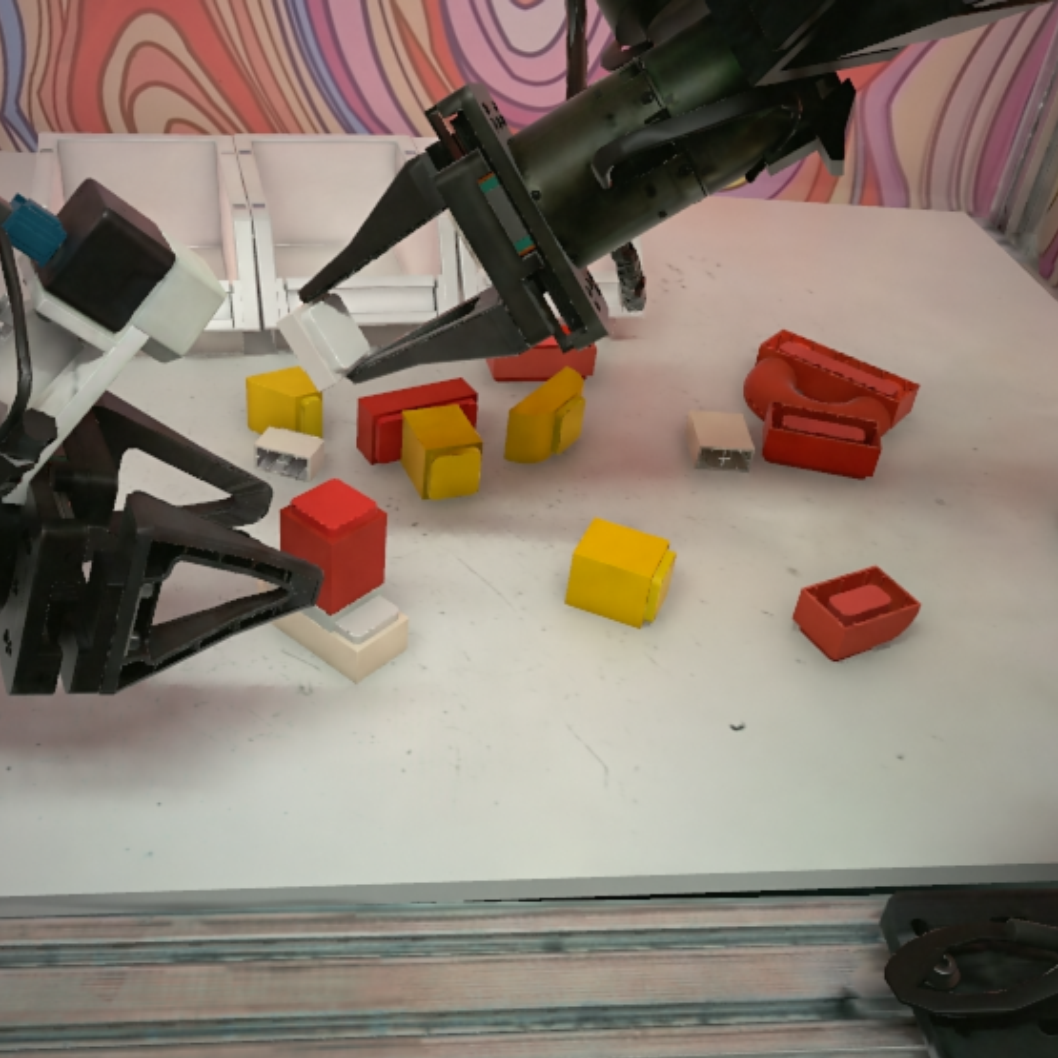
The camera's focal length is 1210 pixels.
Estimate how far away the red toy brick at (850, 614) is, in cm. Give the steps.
Real size ≈ 5.4 cm
Edges: (801, 631), (910, 594)
Size in the image = sqrt((910 - 801)^2 + (631 - 594)^2) = 115 px
Distance from the camera = focal length * real size / size in the image = 1210 * 5.4 / 115 = 56.8 cm
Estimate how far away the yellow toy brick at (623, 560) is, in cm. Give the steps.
Real size ≈ 4.4 cm
Edges: (605, 617), (634, 530)
Size in the image = sqrt((634 - 605)^2 + (617 - 530)^2) = 92 px
Distance from the camera = focal length * real size / size in the image = 1210 * 4.4 / 92 = 57.9 cm
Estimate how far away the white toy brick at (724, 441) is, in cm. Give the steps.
Real size ≈ 3.8 cm
Edges: (686, 439), (752, 443)
Size in the image = sqrt((752 - 686)^2 + (443 - 439)^2) = 66 px
Distance from the camera = focal length * real size / size in the image = 1210 * 3.8 / 66 = 69.7 cm
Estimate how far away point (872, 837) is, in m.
0.481
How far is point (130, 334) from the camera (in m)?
0.358
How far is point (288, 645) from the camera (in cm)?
53.4
